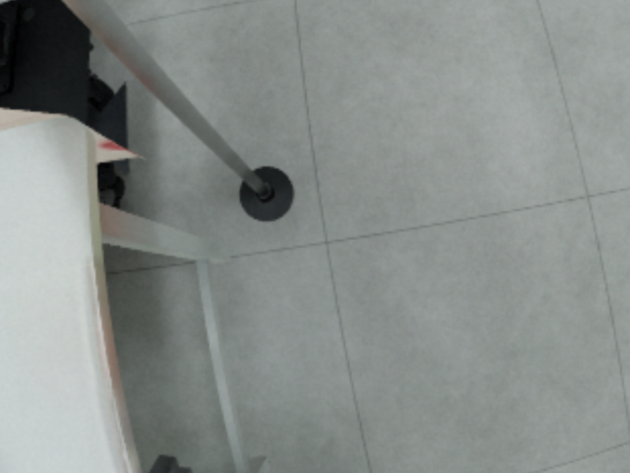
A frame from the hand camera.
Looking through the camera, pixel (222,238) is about 118 cm away.
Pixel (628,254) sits 110 cm from the camera.
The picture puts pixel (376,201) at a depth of 116 cm.
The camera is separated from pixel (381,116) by 117 cm.
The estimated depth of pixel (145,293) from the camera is 118 cm.
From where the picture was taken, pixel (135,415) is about 116 cm away.
